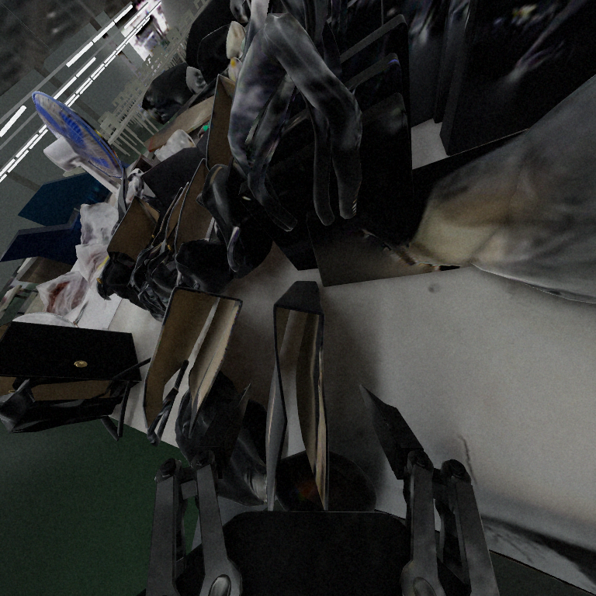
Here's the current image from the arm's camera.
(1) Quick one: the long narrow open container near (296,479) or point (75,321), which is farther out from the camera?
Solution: That's point (75,321).
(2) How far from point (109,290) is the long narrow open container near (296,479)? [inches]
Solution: roughly 26.3 inches
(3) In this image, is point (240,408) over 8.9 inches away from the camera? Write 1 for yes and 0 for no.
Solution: 0
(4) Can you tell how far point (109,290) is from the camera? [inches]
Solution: I'd estimate 21.1 inches.
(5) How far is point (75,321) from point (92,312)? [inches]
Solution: Looks like 6.3 inches.
